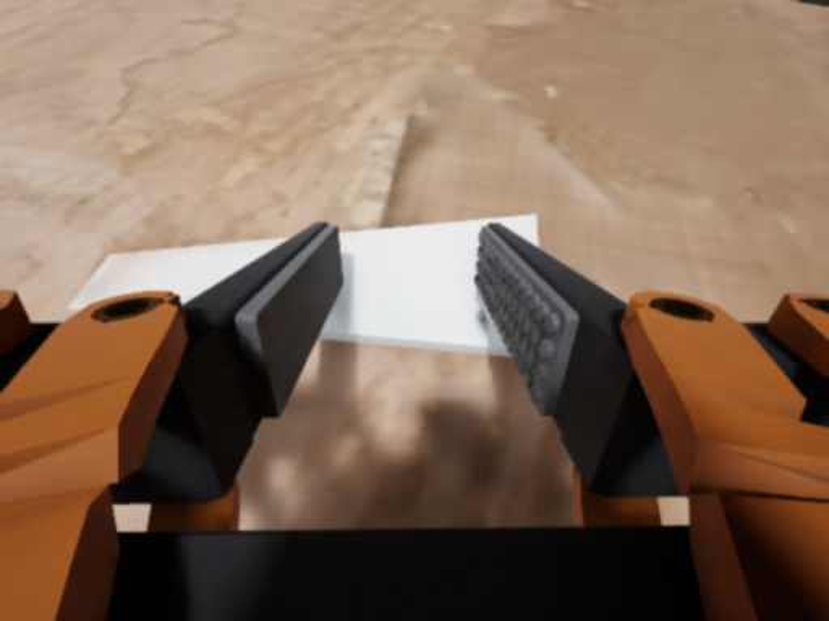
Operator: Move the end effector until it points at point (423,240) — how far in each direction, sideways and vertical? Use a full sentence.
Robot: The alignment correction needed for point (423,240) in the gripper's own frame is 0.6 cm right and 0.1 cm up.
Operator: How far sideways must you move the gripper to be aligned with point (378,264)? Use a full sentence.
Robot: To be in line with point (378,264), the fingertips should slide 1.1 cm left.
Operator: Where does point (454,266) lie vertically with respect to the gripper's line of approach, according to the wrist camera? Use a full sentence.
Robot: Seen from the wrist camera, point (454,266) sits off the gripper axis vertically, at 0.6 cm down.
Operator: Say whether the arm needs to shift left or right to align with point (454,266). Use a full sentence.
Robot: With the gripper as reference, point (454,266) sits to the right.
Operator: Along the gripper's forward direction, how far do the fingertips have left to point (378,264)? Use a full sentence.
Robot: Projected onto the approach axis, the distance from the fingertips to point (378,264) comes to 0.7 cm.
